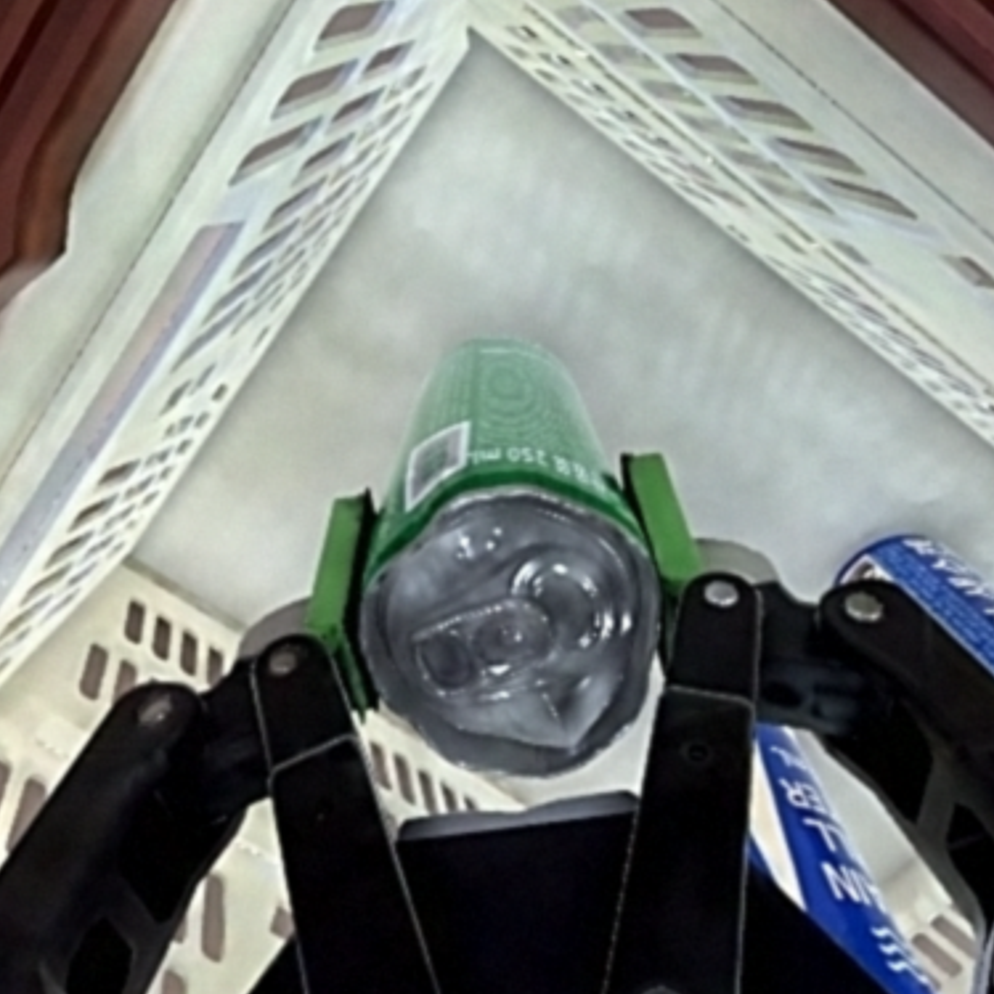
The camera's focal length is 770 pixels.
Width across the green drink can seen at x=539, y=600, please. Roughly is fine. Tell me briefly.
The green drink can seen at x=539, y=600 is approximately 2 inches in width.
